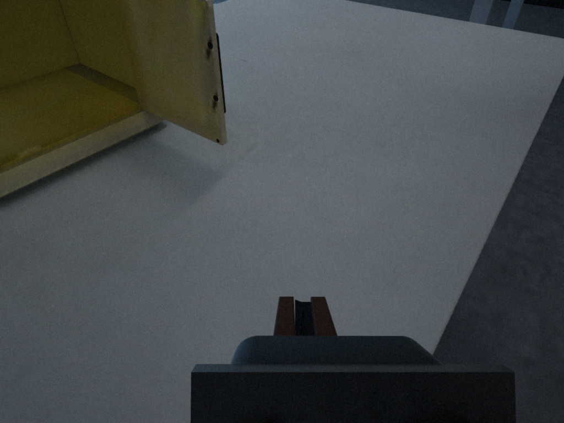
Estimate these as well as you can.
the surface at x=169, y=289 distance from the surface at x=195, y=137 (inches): 8.7
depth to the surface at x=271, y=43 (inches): 28.1
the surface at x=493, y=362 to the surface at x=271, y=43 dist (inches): 40.2
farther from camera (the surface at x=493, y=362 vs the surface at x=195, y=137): surface at x=493, y=362
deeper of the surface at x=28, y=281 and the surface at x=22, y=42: surface at x=22, y=42
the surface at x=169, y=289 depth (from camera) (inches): 12.0
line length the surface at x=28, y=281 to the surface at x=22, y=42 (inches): 13.6
